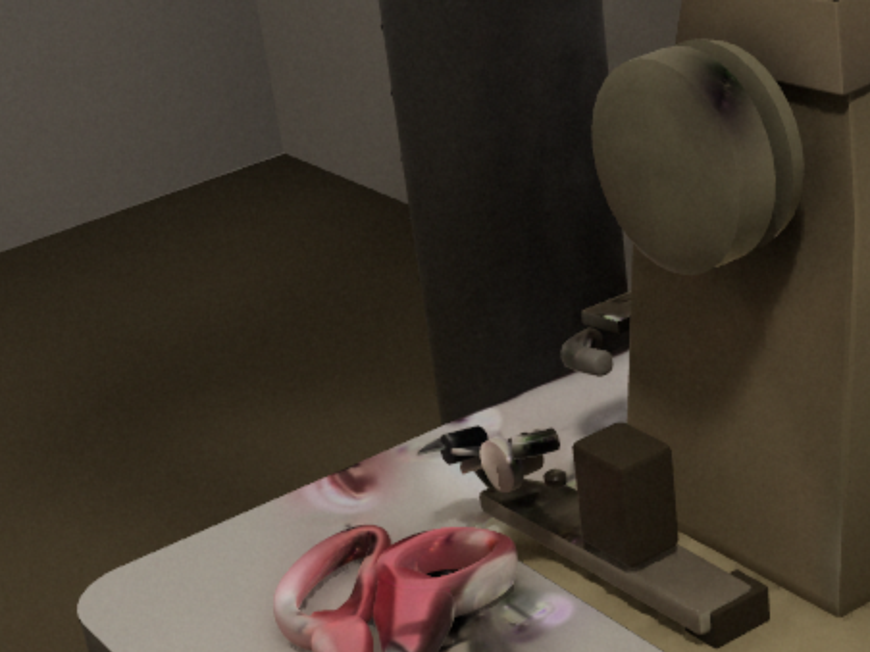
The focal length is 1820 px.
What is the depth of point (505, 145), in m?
1.26
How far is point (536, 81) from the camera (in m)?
1.24
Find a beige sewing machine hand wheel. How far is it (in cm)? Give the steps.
Pixel: (707, 110)
Edges: (656, 50), (740, 257)
Size in the image = √((740 − 656)² + (257 − 50)²) = 223 px
True size ≈ 7.2 cm
Depth = focal length × true size ÷ size in the image = 1820 × 7.2 ÷ 223 = 58.8 cm
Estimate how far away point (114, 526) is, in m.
2.31
